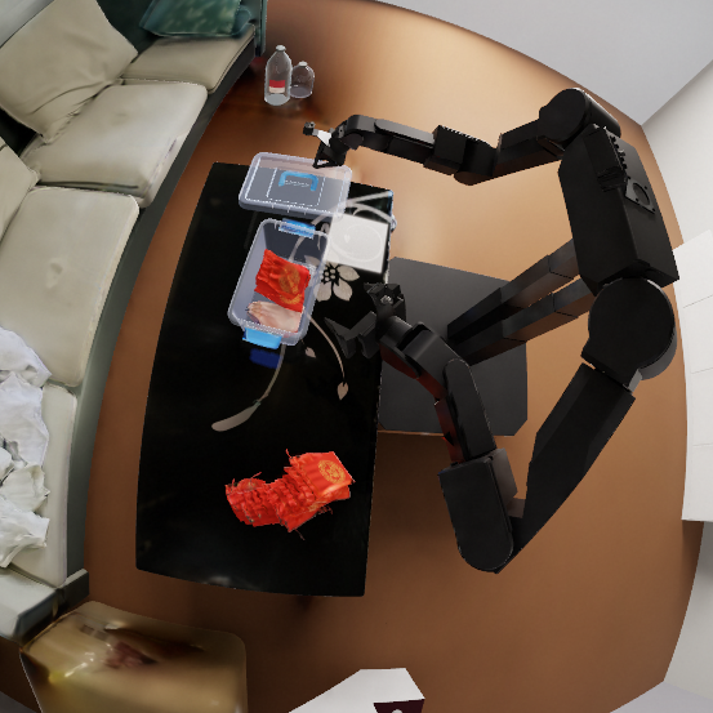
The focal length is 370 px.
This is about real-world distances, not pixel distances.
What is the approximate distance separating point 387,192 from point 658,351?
3.186 ft

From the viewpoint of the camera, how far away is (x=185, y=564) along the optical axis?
76.4 centimetres

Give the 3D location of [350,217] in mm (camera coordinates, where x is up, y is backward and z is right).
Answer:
(419, -1059, -22)

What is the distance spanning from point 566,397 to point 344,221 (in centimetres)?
83.3

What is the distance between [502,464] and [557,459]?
0.095 m

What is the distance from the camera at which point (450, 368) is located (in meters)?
0.538

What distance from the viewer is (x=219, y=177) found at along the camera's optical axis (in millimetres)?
1006

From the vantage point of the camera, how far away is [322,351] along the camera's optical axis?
95.4 centimetres

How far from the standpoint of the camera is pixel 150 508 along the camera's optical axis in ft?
2.553

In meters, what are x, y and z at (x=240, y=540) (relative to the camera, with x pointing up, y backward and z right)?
(-0.457, -0.808, -0.290)

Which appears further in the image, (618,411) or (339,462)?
(339,462)

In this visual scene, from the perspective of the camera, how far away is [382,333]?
0.593m

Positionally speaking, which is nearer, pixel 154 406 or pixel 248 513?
pixel 248 513

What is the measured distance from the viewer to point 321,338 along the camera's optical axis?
96.1cm

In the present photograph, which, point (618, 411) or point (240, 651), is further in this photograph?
point (240, 651)

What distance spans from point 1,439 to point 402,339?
1.244 meters

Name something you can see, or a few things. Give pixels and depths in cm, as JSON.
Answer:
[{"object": "clear bottle", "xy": [273, 87], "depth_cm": 150.0}, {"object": "red drawstring pouch", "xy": [272, 267], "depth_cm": 89.1}, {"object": "clear plastic lid", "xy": [281, 182], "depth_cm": 88.9}]

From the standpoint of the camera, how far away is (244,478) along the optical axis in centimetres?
84.6
